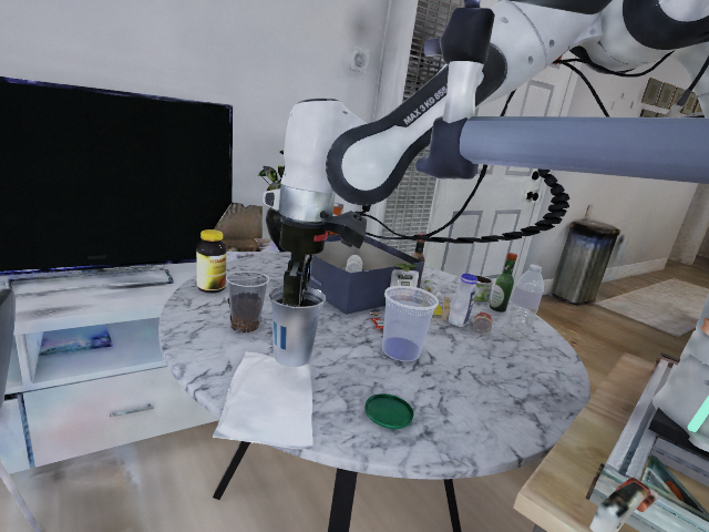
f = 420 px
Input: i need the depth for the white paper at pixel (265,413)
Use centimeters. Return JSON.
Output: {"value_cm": 69.7}
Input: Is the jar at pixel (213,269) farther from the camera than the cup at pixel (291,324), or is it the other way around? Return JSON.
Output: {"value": "jar"}
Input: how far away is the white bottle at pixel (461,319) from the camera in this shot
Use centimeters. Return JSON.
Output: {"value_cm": 111.3}
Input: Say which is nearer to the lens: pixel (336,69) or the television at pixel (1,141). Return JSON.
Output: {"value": "television at pixel (1,141)"}
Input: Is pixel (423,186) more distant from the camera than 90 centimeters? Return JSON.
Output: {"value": true}
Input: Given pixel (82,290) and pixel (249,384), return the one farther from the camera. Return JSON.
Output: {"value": "pixel (82,290)"}
